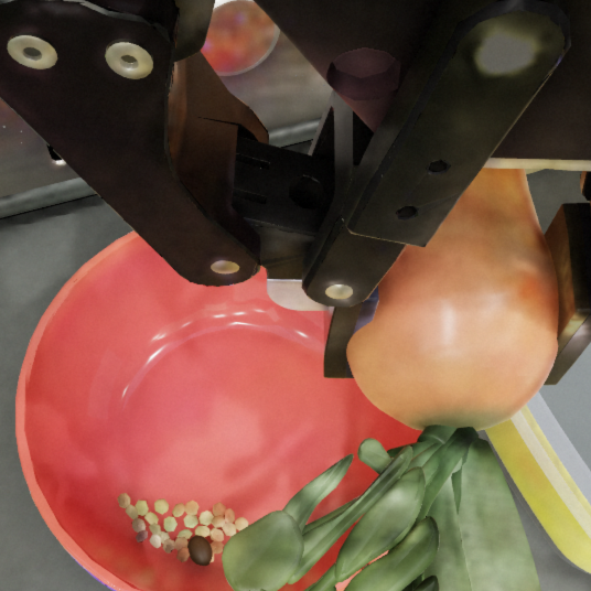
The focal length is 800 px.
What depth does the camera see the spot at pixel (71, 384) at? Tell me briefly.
0.281 m or so.
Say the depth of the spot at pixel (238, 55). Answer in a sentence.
I'd say 0.263 m.
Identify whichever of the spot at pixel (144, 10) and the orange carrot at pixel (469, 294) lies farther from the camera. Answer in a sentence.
The orange carrot at pixel (469, 294) sits farther back.
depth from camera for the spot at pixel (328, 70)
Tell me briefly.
0.091 m from the camera.
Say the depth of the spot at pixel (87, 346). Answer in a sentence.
Its depth is about 0.288 m.
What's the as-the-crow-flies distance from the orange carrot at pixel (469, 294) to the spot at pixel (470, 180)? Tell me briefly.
Looks like 0.046 m.
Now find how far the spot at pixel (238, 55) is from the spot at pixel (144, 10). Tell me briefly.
Straight line: 0.190 m.
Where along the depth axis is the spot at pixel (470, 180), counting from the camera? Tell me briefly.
Close to 0.095 m.
